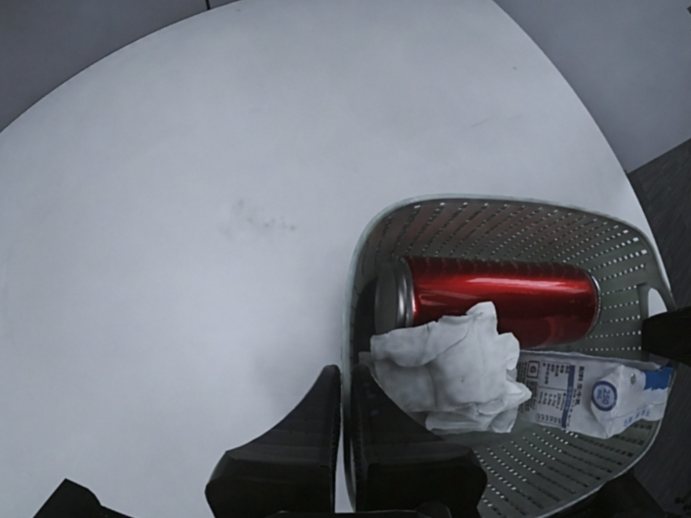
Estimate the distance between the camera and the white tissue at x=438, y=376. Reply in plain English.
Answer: That's 14.5cm.
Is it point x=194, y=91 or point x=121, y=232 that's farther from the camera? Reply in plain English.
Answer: Point x=194, y=91 is further.
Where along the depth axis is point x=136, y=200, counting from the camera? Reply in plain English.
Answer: 22.2cm.
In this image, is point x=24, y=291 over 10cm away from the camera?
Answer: Yes
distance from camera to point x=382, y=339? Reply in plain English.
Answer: Somewhere near 14.3cm.
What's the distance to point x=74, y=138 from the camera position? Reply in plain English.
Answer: The camera is 22.5cm from point x=74, y=138.
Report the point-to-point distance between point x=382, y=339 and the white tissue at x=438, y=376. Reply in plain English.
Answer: 3.5cm
